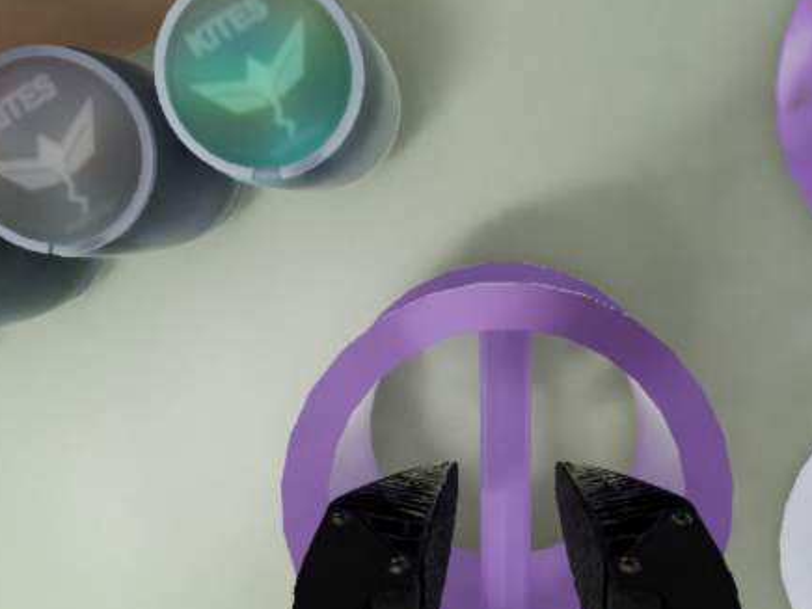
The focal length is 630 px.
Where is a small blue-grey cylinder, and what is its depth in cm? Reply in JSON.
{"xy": [17, 161], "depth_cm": 16.8}
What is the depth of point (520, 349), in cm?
18.7
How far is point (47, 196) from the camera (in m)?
0.17
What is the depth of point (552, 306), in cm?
17.2
